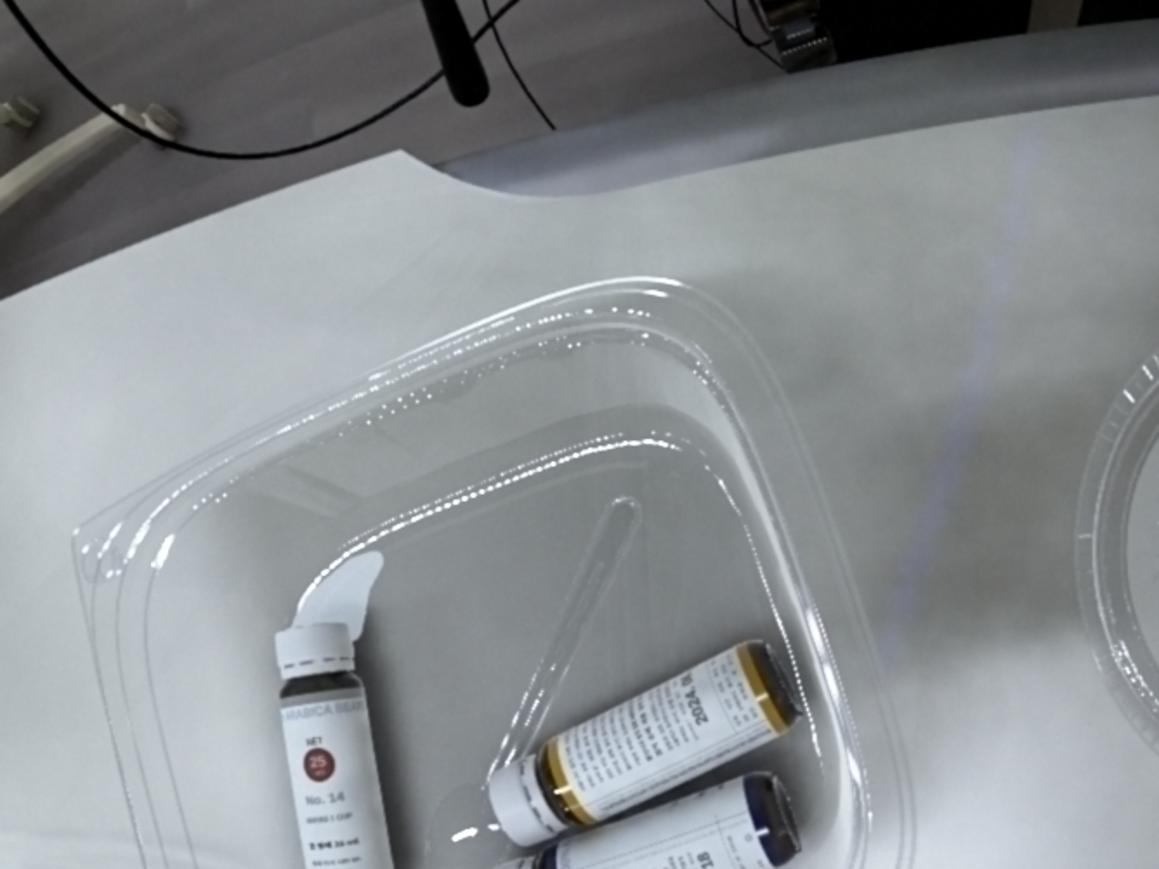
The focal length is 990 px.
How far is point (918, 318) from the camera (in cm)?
23.5
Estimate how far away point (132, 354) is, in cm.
33.7
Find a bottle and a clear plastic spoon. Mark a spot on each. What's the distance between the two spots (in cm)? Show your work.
Bottle: pixel (630, 753), depth: about 22.7 cm
Clear plastic spoon: pixel (467, 868), depth: about 26.3 cm
Offset in the image plane: about 5.6 cm
Depth offset = 26.3 - 22.7 = 3.6 cm
Distance = sqrt(offset in the image plane^2 + depth offset^2) = sqrt(5.6^2 + 3.6^2) = 6.7 cm
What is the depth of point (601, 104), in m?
1.059
